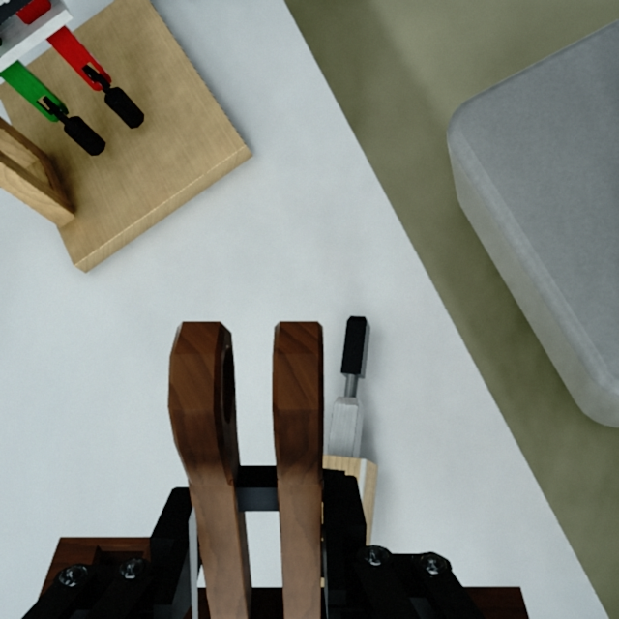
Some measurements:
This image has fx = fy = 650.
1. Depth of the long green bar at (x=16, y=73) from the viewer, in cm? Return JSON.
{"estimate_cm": 33.2}
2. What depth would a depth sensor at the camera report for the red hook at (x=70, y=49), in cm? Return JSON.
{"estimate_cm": 33.7}
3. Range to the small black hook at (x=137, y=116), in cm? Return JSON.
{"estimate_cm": 38.8}
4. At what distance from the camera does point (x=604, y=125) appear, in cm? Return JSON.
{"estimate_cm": 84.1}
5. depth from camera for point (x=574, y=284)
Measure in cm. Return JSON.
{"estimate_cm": 78.7}
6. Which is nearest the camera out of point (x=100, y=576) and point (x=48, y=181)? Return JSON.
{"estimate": "point (x=100, y=576)"}
